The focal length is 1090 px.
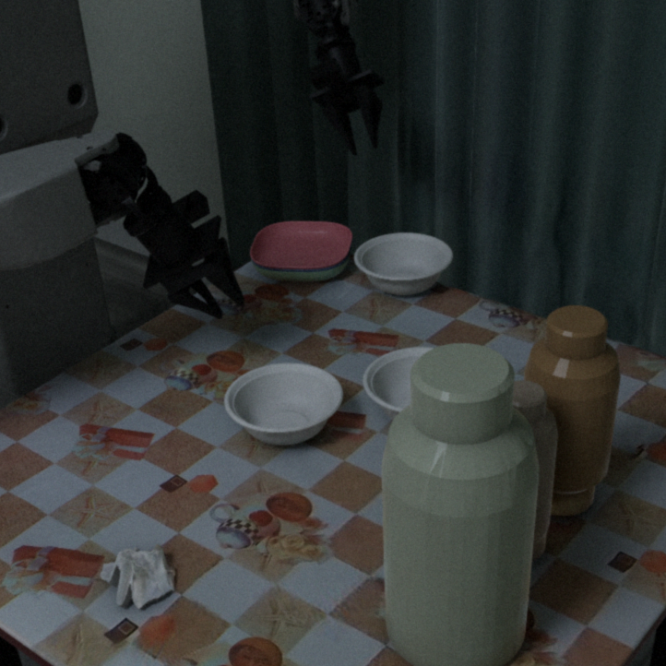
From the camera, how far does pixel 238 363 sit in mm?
1404

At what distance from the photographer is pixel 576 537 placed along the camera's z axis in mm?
1097

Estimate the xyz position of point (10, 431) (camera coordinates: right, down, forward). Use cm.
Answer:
(-38.7, 11.8, 130.0)

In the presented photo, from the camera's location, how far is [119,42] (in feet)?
8.781

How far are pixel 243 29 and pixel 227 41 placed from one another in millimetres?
44

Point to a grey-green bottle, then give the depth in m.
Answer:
(449, 531), 0.854 m

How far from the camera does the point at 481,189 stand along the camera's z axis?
187.9 cm

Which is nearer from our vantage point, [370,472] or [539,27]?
[370,472]

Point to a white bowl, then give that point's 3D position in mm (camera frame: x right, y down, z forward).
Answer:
(272, 413), at (-72, 97, 1302)

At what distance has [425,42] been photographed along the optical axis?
1865 mm

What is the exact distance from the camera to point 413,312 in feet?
4.894

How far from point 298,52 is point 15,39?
35.28 inches

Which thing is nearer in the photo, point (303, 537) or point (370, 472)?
point (303, 537)

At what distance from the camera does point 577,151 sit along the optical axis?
176.8 cm

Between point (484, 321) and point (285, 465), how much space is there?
0.389 meters

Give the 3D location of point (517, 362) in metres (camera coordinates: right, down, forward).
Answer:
(0.232, 0.038, 1.374)

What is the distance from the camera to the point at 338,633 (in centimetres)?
100.0

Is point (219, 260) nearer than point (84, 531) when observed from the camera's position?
No

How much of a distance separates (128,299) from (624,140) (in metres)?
1.041
